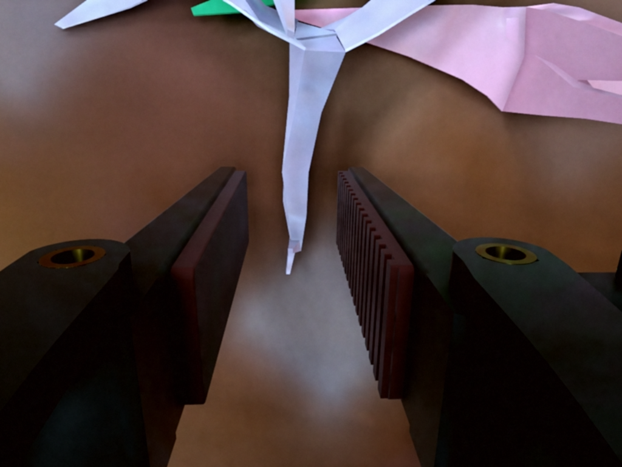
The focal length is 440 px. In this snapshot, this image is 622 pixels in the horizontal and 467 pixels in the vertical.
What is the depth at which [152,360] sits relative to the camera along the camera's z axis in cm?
4.8

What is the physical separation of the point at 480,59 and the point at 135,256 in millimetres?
108

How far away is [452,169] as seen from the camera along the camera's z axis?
137mm

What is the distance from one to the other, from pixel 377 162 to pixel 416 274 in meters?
0.087

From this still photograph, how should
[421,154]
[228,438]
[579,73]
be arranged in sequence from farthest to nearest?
1. [228,438]
2. [421,154]
3. [579,73]

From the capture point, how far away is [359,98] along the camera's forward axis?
0.132 metres

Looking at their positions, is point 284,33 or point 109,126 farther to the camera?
point 109,126

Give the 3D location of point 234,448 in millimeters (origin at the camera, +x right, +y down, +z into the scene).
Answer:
(-31, 88, 179)

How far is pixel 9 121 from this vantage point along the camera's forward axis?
0.142 metres

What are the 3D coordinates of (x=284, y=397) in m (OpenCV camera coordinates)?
(-0.010, 0.064, 0.169)

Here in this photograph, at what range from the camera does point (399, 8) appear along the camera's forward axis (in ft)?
0.337

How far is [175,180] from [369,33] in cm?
7.8

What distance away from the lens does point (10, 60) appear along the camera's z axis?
0.135 m

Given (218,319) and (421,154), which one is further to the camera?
(421,154)

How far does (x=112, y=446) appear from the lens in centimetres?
4.5

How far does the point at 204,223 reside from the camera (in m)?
0.074

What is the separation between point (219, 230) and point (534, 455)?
55 mm

